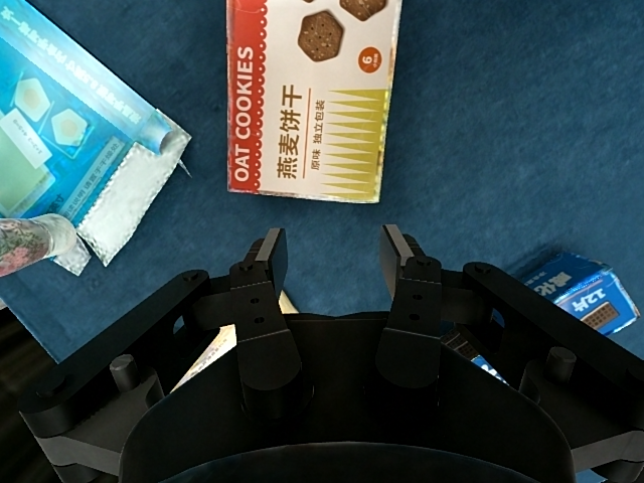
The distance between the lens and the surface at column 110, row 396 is 0.08 m.
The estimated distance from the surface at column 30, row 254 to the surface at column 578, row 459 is 0.31 m.
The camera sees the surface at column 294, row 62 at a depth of 0.19 m.
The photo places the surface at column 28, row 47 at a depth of 0.23 m.
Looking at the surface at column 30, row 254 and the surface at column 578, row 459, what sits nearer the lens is the surface at column 578, row 459.
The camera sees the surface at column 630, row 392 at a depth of 0.06 m.
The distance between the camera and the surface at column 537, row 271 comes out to 0.26 m.
